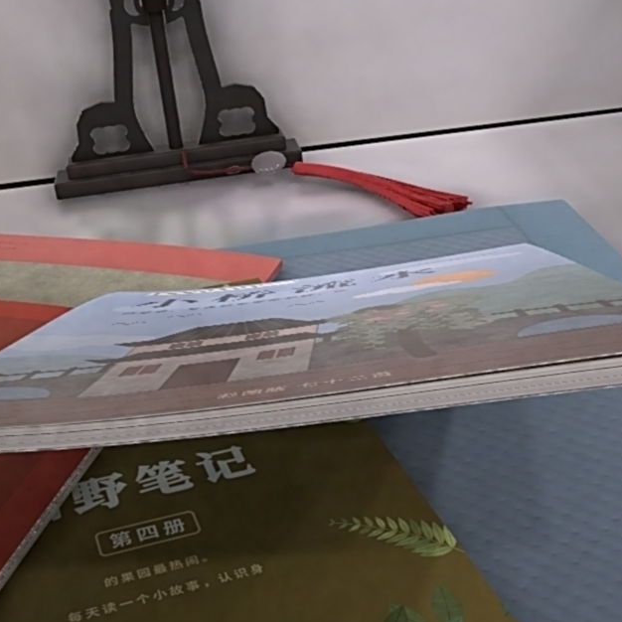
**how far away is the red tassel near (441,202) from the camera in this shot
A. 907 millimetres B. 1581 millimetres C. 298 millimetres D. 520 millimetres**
D.

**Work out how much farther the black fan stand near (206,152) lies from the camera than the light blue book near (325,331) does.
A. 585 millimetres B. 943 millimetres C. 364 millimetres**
C.

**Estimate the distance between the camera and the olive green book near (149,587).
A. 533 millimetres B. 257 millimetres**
B.

